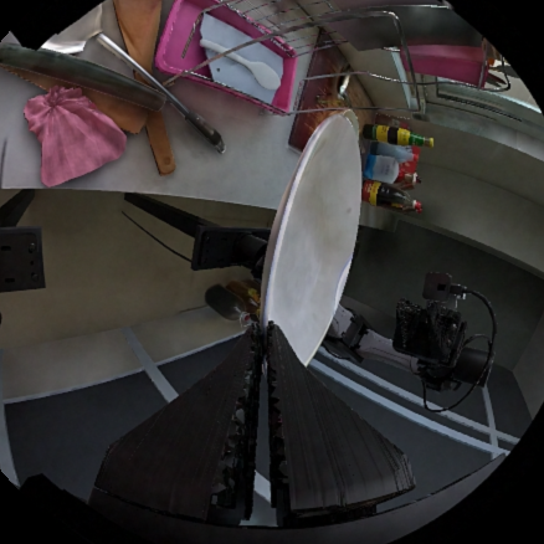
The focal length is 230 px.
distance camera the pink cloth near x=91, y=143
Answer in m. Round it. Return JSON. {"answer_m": 0.18}
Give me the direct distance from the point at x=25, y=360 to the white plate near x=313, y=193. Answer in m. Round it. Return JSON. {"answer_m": 1.29}
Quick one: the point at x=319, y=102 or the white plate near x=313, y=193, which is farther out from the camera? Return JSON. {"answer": "point at x=319, y=102"}
